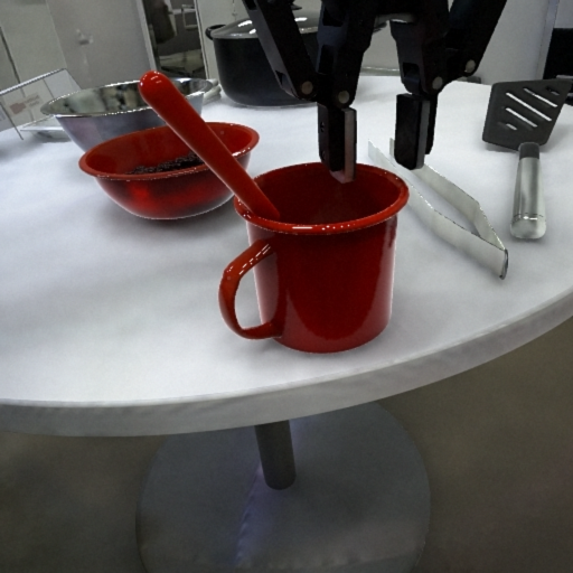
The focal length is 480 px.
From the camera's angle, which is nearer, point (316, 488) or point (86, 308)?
point (86, 308)

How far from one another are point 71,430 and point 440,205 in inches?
12.98

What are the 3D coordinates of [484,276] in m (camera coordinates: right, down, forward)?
(0.130, -0.006, 0.318)

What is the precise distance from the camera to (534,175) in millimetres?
399

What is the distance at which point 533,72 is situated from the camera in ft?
4.359

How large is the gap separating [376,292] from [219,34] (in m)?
0.653

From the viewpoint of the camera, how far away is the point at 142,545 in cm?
91.7

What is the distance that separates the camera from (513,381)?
1226mm

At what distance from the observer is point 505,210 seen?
397mm

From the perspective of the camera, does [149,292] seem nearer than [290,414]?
No

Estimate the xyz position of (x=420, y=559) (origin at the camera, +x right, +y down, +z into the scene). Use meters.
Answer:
(0.244, 0.497, 0.880)

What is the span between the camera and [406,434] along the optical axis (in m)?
1.074

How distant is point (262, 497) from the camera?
966 millimetres

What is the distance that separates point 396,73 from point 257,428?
1328 millimetres

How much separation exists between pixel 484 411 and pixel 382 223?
1.066 meters

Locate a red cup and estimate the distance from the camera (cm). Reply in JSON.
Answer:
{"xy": [334, 228], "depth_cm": 21.7}

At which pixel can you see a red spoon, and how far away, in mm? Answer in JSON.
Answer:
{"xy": [228, 168], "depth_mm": 212}

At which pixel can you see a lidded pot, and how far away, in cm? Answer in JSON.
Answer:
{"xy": [242, 29], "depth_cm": 73.3}

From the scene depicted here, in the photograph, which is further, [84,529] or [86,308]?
[84,529]

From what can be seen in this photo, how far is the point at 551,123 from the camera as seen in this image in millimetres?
512

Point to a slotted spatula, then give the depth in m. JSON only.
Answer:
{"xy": [525, 197], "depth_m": 0.369}
